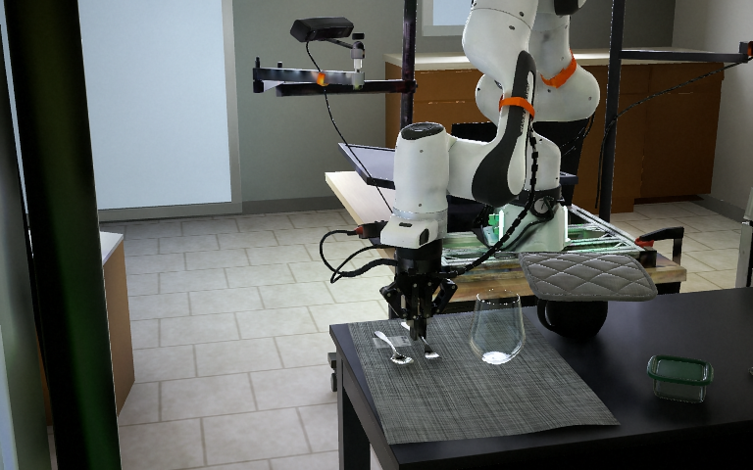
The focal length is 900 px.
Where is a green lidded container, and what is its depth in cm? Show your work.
Location: (686, 390)
Edge pixels: (653, 388), (704, 395)
Apparent size = sqrt((704 - 653)**2 + (395 - 388)**2) = 51 px
Real size ~ 7.2 cm
Distance = focal length * real size / apparent size = 900 * 7.2 / 51 = 127.1 cm
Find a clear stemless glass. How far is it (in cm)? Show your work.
Location: (504, 309)
Edge pixels: (497, 289), (497, 364)
Apparent size = 364 - 289 = 75 px
Real size ~ 12.2 cm
Distance = focal length * real size / apparent size = 900 * 12.2 / 75 = 146.4 cm
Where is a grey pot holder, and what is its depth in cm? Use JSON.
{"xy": [598, 285], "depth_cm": 148.5}
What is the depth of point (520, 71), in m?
1.448
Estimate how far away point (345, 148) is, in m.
2.521
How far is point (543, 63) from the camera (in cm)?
177.5
